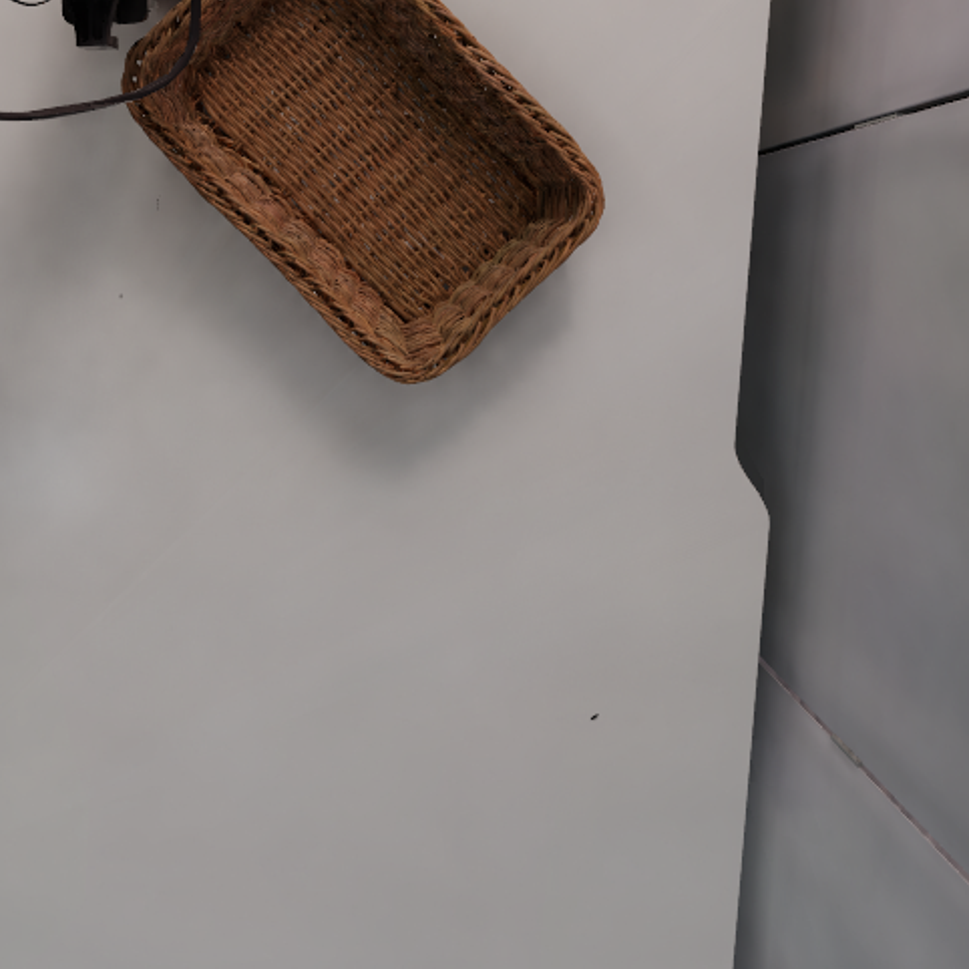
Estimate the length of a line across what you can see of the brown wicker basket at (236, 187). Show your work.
Physical size ~ 20.0 cm
Opposite edges: (253, 245), (471, 34)
Apparent size = sqrt((471 - 253)**2 + (245 - 34)**2) = 303 px
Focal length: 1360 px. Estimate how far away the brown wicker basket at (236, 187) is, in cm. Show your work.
Distance from the camera = focal length * physical size / apparent size = 1360 * 20.0 / 303 = 89.8 cm
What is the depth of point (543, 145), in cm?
91.5
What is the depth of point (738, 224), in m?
0.966
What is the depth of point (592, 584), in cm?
97.9
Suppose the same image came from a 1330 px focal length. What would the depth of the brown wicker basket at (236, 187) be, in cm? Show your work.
Distance from the camera = focal length * physical size / apparent size = 1330 * 20.0 / 303 = 87.8 cm
